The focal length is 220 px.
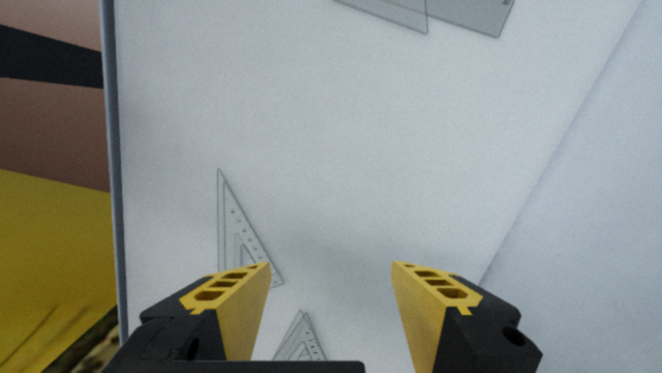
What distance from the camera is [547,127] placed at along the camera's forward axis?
0.170 m

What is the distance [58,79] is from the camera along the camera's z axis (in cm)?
22.8

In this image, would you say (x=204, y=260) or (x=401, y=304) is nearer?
(x=401, y=304)

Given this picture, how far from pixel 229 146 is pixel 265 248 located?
96 mm

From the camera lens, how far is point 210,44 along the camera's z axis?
151 mm

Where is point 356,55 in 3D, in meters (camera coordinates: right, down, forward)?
(0.018, -0.092, 0.154)

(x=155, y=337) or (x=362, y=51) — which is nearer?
(x=155, y=337)

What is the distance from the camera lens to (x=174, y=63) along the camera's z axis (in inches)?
6.10

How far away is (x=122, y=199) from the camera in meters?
0.187

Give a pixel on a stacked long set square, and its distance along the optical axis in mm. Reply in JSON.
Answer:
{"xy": [233, 255], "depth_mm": 200}

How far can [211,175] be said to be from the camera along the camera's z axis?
18.1 centimetres

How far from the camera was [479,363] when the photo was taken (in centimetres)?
6.5

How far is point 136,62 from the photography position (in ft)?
0.507

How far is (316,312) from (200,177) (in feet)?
0.567

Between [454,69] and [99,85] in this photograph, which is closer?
[454,69]

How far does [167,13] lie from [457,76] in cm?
20.5

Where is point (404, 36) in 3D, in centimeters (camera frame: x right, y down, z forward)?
(5.1, -10.3, 15.1)
